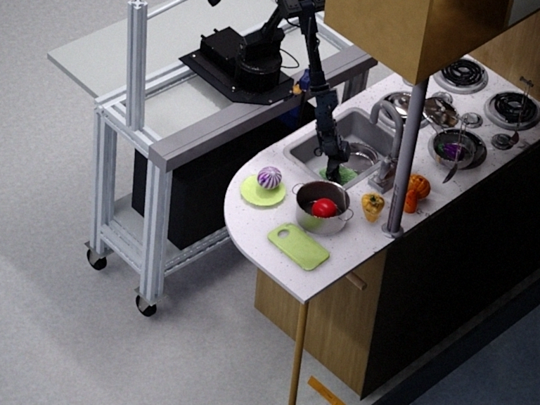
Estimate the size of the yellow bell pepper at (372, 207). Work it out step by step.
Physical size ≈ 6.5 cm
Edges: (372, 192), (372, 222)
Size in the image = 222 - 192 = 30 px
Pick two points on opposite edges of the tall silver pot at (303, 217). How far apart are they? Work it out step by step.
Physical size ≈ 11.6 cm
Edges: (295, 211), (350, 203)
Size in the image = √((350 - 295)² + (211 - 203)²) = 56 px
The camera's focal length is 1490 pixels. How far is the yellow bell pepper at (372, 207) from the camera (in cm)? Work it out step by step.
Distance from the camera = focal length · physical size / size in the image = 1490 · 6.5 / 30 = 322.8 cm
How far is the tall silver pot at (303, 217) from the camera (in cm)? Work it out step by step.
Distance from the camera = focal length · physical size / size in the image = 1490 · 11.6 / 56 = 308.6 cm
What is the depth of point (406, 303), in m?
3.345
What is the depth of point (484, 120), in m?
3.411
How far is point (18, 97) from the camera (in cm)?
415.9
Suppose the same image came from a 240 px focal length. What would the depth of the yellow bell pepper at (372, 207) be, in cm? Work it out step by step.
Distance from the camera = focal length · physical size / size in the image = 240 · 6.5 / 30 = 52.0 cm
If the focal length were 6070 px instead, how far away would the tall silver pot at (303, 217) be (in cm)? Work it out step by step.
Distance from the camera = focal length · physical size / size in the image = 6070 · 11.6 / 56 = 1257.4 cm
